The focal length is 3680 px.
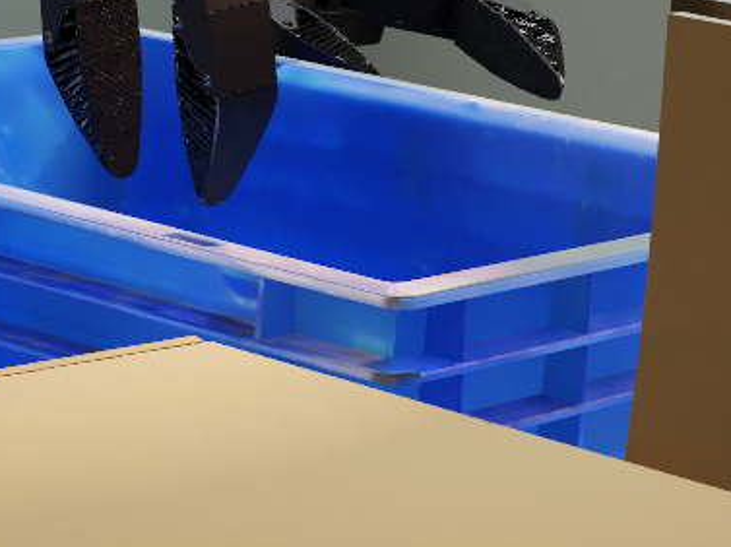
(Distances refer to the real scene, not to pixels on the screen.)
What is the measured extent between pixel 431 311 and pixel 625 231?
27.7 cm

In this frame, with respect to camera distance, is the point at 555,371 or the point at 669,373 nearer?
the point at 669,373

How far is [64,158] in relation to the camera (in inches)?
59.70

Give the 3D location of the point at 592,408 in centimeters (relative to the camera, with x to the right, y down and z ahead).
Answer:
(7.2, 4.3, 117.0)

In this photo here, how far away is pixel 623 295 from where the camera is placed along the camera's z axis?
1.201 m

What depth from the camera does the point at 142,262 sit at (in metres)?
1.174

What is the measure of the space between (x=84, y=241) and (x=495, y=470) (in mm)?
367

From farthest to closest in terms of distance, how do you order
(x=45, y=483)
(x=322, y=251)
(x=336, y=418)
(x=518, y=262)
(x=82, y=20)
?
(x=322, y=251), (x=82, y=20), (x=518, y=262), (x=336, y=418), (x=45, y=483)

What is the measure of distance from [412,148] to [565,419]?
0.963 feet

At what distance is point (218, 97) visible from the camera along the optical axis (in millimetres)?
1300

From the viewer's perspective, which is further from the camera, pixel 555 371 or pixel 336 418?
pixel 555 371

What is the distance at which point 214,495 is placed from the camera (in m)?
0.814

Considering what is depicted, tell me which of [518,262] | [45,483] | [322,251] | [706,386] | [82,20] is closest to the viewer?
[45,483]

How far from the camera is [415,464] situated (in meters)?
0.849

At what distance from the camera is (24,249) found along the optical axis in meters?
1.208

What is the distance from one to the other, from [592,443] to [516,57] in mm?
482

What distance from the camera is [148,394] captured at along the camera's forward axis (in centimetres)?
89.6

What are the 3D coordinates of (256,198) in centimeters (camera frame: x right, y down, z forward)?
(-4.4, -3.0, 150.0)

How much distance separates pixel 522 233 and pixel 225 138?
0.500 ft

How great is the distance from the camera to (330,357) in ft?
3.637

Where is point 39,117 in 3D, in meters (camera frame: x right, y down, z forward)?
(-0.133, -0.064, 1.501)

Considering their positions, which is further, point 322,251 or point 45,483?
point 322,251

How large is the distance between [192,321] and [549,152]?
29.4cm
